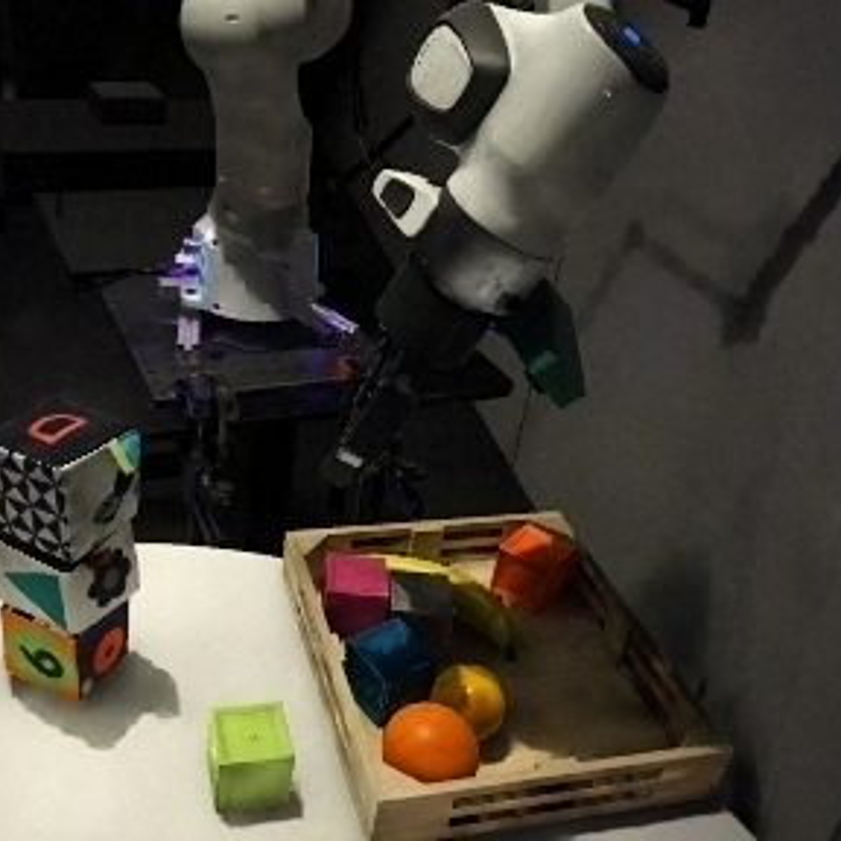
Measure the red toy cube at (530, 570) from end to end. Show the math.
Actual size ≈ 7.4 cm
Opposite edges: (514, 603), (548, 534)
Apparent size = √((548 - 514)² + (603 - 534)²) = 77 px
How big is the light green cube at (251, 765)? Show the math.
Actual size ≈ 7.3 cm
Opposite edges: (244, 704), (256, 808)
Apparent size = √((256 - 244)² + (808 - 704)²) = 105 px
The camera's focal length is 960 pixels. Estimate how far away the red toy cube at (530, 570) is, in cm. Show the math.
Depth = focal length × actual size / apparent size = 960 × 7.4 / 77 = 92.3 cm
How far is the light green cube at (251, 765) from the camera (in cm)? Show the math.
Depth = focal length × actual size / apparent size = 960 × 7.3 / 105 = 66.7 cm
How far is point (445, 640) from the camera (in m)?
0.83
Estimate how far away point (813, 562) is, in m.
1.38
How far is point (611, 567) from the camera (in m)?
1.96
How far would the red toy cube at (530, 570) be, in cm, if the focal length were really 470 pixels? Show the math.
Depth = focal length × actual size / apparent size = 470 × 7.4 / 77 = 45.2 cm
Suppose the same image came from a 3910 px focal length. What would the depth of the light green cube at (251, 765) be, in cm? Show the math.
Depth = focal length × actual size / apparent size = 3910 × 7.3 / 105 = 271.8 cm
